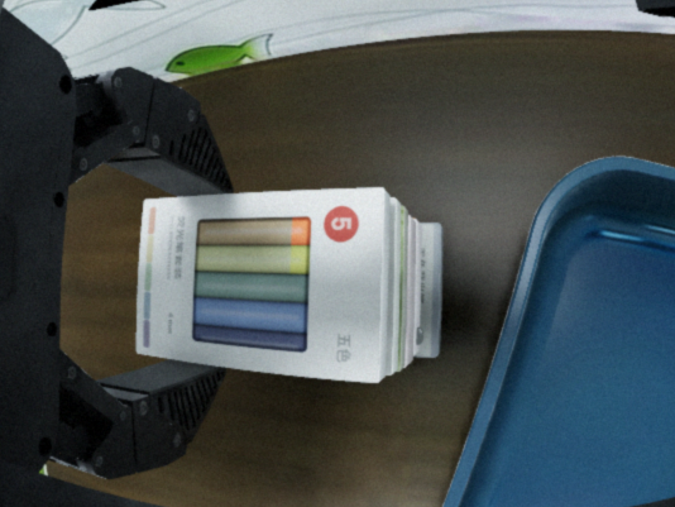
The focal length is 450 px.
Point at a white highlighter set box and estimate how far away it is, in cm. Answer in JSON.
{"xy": [219, 269], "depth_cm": 18.5}
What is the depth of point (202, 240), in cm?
18.9
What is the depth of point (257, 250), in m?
0.181
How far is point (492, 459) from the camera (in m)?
0.247
